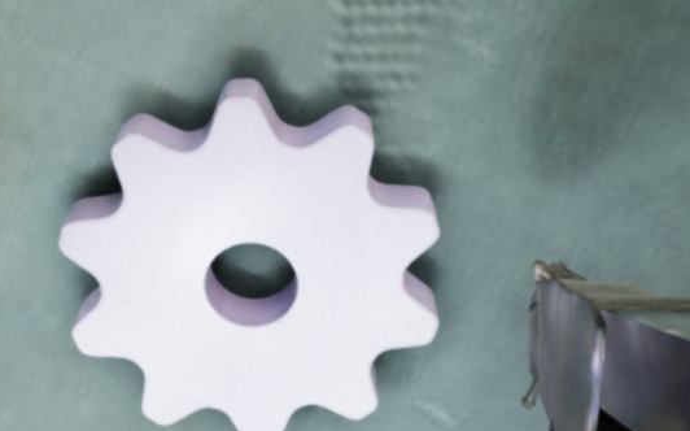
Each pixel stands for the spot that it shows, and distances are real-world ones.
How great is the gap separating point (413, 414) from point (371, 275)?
0.102ft

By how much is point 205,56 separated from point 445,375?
2.41 inches

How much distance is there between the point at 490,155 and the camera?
16.0cm

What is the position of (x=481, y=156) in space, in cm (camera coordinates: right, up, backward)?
(1.9, 0.8, -16.0)

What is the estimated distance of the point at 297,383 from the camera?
6.41 inches

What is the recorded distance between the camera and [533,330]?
5.43 inches

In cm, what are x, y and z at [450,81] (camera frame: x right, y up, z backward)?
(1.4, 1.8, -15.5)

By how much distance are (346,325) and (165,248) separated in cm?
2.8

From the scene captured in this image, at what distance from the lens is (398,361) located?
172 millimetres

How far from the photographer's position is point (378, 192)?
0.16 m

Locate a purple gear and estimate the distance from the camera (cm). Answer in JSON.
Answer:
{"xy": [175, 307], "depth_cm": 15.7}

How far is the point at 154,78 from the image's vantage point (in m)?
0.15

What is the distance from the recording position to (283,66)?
15.4 centimetres

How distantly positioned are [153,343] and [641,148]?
0.07 m

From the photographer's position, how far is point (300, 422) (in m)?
0.18
